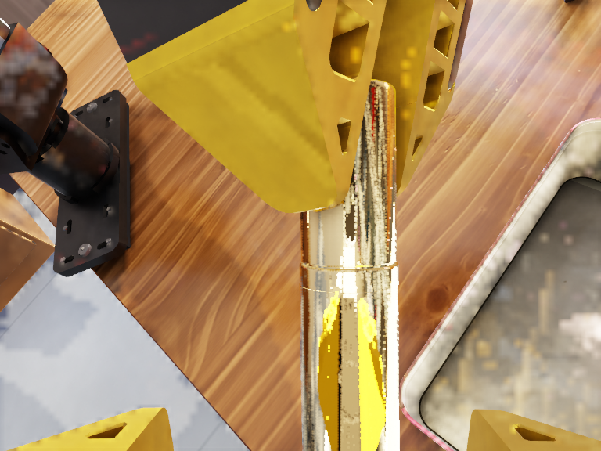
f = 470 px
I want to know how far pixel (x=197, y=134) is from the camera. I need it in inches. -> 3.2 in.
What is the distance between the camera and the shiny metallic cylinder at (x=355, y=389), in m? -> 0.091 m.
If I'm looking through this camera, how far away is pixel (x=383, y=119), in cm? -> 9.1 cm.
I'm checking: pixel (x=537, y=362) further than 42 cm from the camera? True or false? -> False.
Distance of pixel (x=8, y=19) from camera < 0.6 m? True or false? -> False.
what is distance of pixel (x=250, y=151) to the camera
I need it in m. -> 0.081 m.
